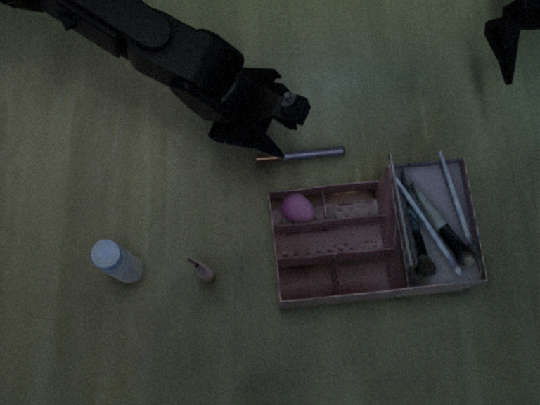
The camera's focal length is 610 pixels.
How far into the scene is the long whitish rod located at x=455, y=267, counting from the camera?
0.770 m
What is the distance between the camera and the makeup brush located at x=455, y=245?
0.767 m
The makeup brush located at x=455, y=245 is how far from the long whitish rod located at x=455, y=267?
0.029 m
